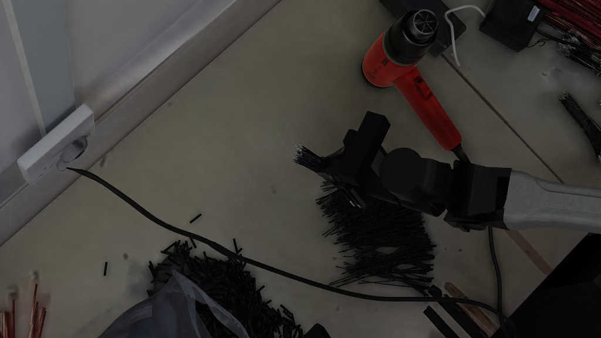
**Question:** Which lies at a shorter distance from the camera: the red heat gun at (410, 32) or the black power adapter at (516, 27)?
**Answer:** Looks like the red heat gun.

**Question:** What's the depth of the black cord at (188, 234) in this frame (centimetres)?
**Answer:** 128 centimeters.

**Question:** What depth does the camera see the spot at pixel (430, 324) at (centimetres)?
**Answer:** Its depth is about 158 centimeters.

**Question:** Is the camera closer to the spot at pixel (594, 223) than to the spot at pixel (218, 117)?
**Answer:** yes

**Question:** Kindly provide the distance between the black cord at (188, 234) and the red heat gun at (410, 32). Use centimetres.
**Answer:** I'd say 40 centimeters.

